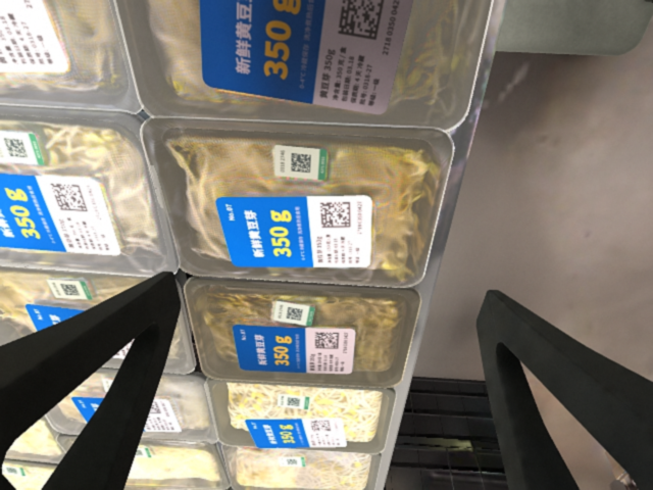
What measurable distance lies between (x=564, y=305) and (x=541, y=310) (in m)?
0.079

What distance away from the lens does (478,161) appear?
112.6 centimetres

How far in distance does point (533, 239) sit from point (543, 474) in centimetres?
133.1

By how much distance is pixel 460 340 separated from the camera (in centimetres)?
155.7

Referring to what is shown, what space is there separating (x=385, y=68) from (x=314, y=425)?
0.340 metres

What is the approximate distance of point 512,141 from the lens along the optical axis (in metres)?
1.087

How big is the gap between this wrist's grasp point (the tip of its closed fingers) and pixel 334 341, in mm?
219

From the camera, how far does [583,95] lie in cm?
101.0

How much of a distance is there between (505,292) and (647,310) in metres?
0.521

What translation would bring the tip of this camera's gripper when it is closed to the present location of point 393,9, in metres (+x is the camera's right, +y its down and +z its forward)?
(0.031, -0.126, 0.071)

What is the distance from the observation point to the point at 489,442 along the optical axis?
1.464 metres

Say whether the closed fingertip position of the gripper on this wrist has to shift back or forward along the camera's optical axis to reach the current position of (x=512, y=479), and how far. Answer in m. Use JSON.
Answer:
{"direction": "back", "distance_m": 0.022}

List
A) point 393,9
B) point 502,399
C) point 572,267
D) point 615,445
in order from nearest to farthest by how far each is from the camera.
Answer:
point 615,445 → point 502,399 → point 393,9 → point 572,267

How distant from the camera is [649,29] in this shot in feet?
3.015

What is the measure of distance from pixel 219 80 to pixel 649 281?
162.9 centimetres

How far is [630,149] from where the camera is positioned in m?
1.085

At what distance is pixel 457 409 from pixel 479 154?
1.026 meters

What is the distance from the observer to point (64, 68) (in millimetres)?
215

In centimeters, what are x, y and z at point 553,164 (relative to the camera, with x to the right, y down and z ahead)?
(64.2, -22.7, 112.1)

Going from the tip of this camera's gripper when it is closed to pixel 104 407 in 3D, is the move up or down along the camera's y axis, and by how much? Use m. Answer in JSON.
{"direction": "down", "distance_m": 0.024}

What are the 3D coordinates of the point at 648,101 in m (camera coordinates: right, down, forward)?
(0.821, -0.366, 1.011)

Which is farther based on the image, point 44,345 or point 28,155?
point 28,155

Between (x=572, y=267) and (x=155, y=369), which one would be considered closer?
(x=155, y=369)

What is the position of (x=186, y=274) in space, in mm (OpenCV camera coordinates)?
(-128, 27, 363)

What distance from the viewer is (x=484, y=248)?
4.259 feet

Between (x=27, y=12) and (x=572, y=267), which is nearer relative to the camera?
(x=27, y=12)

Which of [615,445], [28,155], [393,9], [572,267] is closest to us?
[615,445]
